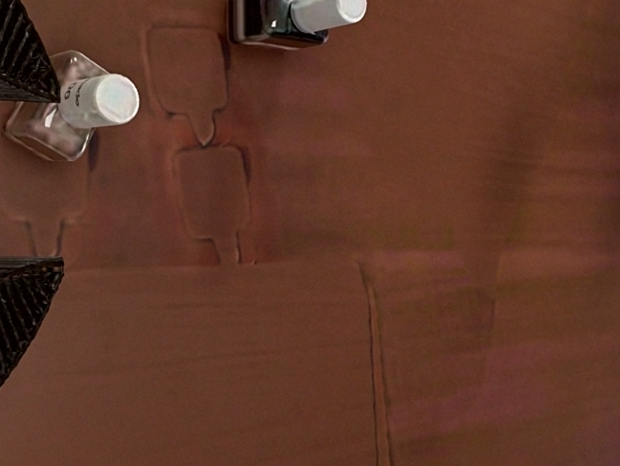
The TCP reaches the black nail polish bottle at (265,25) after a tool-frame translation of 0.040 meters right, 0.067 meters up and 0.144 meters forward.
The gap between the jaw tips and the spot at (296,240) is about 0.205 meters.
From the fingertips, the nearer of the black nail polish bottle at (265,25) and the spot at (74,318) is the spot at (74,318).
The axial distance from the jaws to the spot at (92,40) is 0.122 meters.
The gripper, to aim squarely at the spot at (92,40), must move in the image up.
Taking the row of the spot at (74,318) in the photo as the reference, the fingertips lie above it.
